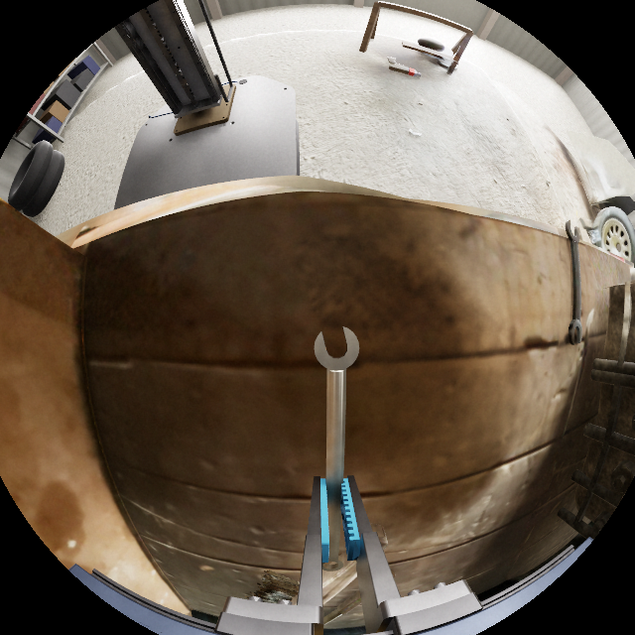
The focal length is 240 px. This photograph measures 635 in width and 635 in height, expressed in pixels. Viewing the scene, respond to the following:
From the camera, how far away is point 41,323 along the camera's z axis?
0.103 m

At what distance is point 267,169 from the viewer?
475 mm

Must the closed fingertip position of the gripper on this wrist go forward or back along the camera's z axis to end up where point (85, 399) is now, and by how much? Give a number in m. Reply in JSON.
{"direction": "forward", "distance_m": 0.032}

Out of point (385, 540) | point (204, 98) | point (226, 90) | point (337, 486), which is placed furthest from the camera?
point (226, 90)

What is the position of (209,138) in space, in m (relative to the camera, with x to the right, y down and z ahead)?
(-0.283, -0.472, 0.479)

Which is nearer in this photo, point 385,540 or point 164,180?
point 385,540

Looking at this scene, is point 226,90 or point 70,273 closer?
point 70,273

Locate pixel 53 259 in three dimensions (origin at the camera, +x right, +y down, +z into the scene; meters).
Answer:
(-0.221, -0.048, 0.113)

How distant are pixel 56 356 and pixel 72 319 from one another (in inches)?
1.49

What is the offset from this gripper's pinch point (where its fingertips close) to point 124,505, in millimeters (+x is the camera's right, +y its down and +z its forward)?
(-219, 110, 36)

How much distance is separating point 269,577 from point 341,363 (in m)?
0.249

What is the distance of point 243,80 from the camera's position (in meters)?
0.482

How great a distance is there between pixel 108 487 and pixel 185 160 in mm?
686

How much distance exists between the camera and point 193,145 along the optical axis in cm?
47.9

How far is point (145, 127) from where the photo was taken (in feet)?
1.588

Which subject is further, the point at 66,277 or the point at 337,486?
the point at 66,277

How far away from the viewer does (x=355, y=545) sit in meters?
0.065

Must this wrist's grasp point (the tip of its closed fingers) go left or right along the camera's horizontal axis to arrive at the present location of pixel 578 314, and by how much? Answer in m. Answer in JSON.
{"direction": "right", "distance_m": 0.254}

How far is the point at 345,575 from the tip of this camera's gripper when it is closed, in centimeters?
12.7

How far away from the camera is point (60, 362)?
0.121 meters

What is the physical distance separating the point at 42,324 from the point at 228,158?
539mm

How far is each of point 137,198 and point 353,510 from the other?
75.3cm

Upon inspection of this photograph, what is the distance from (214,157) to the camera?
0.477m

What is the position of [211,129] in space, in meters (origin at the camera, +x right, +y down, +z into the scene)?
(-0.286, -0.508, 0.480)

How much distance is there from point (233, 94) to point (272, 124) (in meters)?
0.210

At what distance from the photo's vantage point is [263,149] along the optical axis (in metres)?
0.476

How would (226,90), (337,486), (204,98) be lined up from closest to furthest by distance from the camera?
(337,486)
(204,98)
(226,90)
